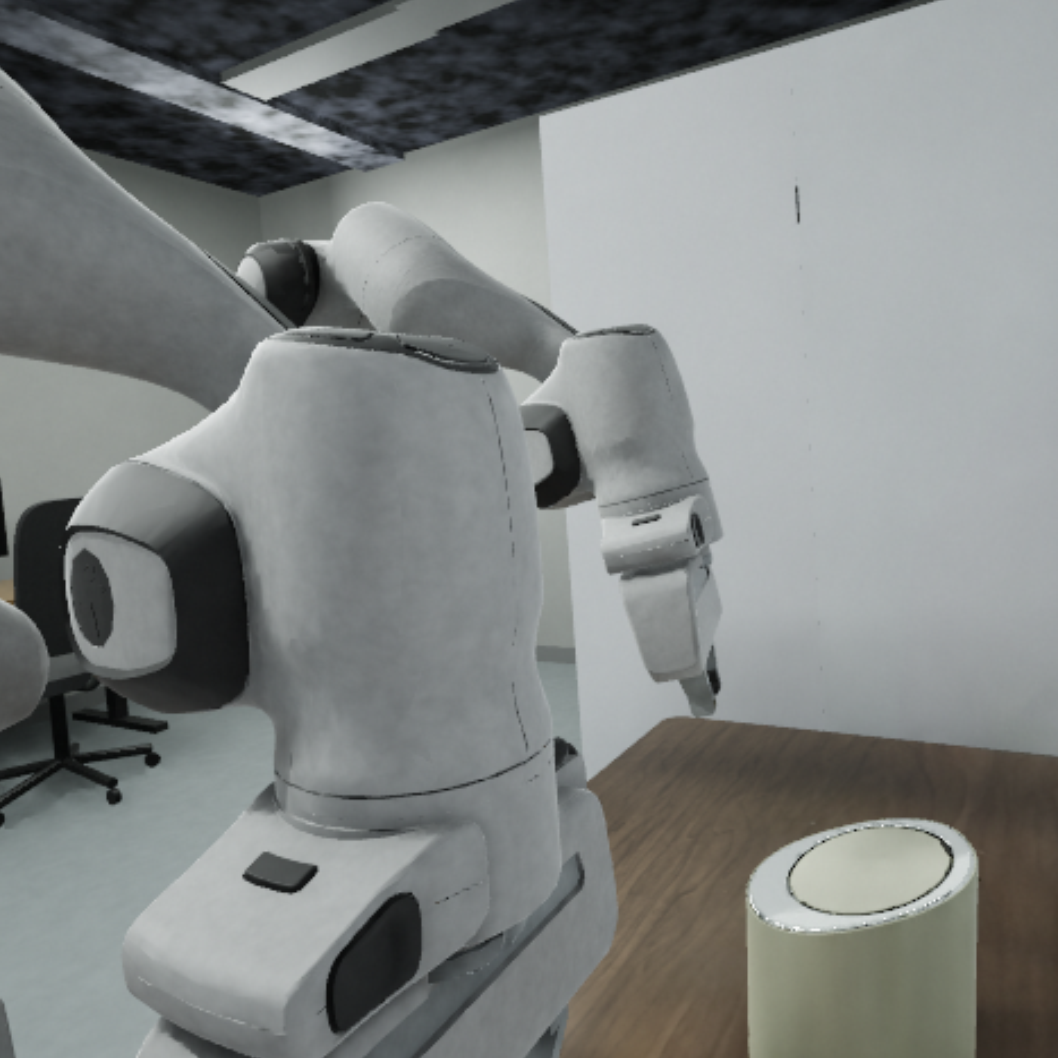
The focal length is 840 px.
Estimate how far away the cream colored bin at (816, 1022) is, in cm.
49.7
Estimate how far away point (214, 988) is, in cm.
19.4
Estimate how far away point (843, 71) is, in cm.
111.5
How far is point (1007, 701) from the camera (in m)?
1.081
